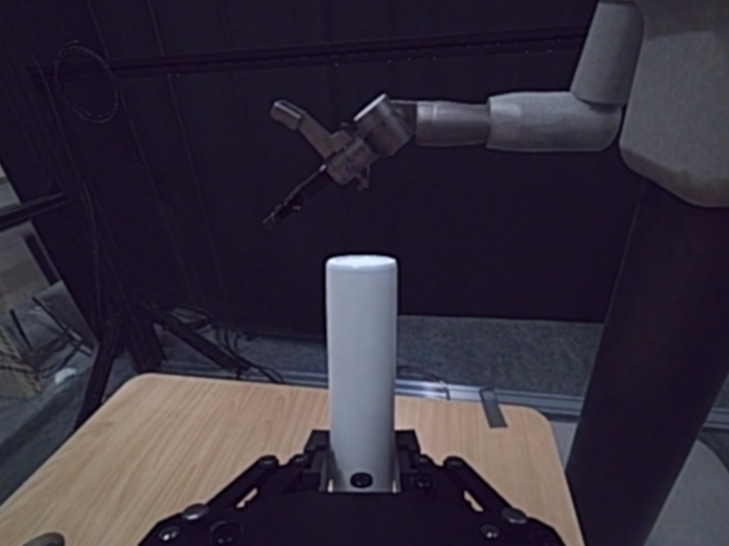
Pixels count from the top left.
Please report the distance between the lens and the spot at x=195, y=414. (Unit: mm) Approximately 523 millimeters.
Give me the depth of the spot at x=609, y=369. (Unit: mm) Approximately 474 millimeters.
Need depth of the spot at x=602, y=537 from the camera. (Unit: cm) Approximately 56.5 centimeters.
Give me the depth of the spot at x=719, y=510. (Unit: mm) Approximately 664 millimeters.
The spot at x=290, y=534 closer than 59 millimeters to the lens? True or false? False.
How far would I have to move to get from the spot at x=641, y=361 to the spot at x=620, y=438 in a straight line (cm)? Approximately 12.2 centimeters.
